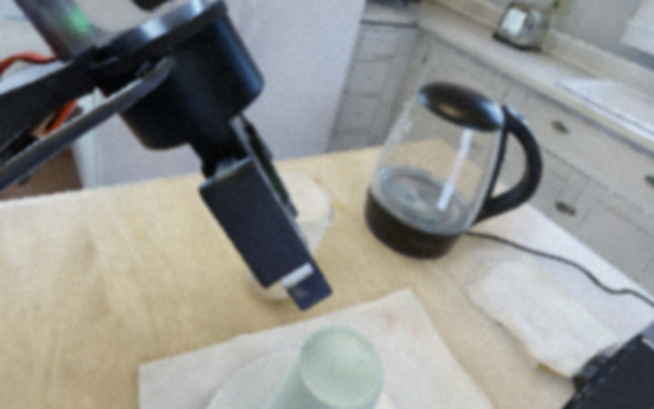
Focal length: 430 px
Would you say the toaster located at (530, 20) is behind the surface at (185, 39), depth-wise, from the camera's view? yes
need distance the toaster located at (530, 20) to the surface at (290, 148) 1.23 m
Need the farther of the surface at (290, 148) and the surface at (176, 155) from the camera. the surface at (290, 148)
